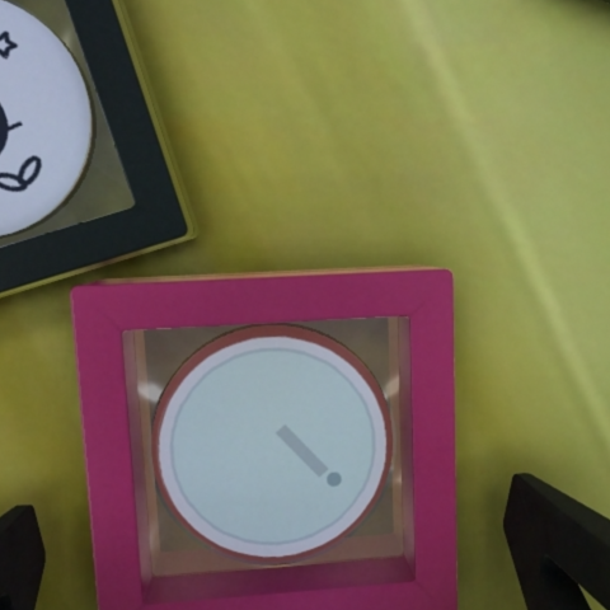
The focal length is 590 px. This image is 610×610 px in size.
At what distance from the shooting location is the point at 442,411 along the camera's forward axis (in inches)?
4.24

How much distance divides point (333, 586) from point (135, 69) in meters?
0.099

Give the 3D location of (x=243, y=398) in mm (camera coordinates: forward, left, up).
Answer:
(112, 12, -18)

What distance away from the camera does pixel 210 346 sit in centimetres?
11.1

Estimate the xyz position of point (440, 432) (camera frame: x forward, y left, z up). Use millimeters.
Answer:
(108, -25, -24)

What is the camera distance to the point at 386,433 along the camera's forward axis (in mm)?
115

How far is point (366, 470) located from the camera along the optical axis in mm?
115

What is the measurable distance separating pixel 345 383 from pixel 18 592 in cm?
6.7

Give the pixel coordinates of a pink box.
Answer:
(315, 483)

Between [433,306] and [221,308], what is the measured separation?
0.124 ft

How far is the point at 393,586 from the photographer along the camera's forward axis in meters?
0.111

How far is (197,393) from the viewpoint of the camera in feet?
0.365

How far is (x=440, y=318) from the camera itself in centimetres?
10.6

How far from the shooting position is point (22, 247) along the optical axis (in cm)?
9.9

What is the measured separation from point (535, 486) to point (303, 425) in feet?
0.142
